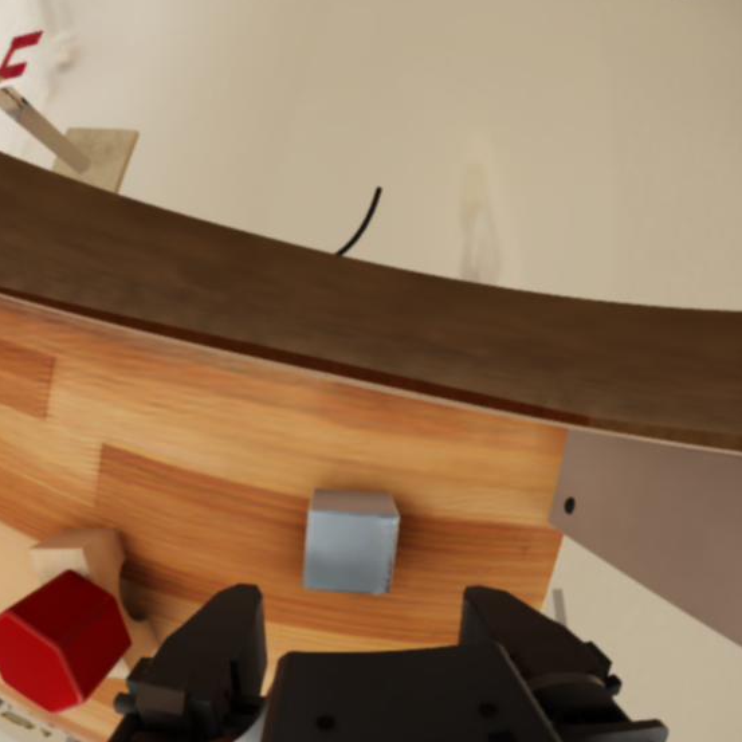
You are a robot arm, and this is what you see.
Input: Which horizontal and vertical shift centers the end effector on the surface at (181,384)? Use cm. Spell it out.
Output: Seven centimetres to the left and six centimetres up.
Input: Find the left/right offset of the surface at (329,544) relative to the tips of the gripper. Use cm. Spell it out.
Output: One centimetre to the left.
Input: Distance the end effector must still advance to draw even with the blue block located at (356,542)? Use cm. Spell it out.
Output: Three centimetres.
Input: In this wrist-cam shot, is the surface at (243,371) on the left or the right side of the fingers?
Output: Left.
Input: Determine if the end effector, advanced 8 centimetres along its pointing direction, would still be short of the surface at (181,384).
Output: Nope.
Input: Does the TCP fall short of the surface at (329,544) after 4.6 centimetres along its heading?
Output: Nope.
